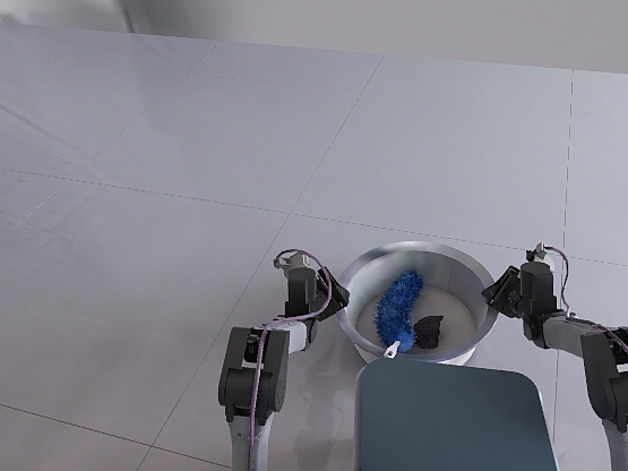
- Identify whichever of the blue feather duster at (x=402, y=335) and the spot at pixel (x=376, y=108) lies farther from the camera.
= spot at pixel (x=376, y=108)
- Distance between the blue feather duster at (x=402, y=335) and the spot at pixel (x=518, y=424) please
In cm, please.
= 42
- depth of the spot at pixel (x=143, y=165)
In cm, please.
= 209
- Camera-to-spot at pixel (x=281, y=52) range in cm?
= 272
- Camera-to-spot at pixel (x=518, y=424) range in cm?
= 88
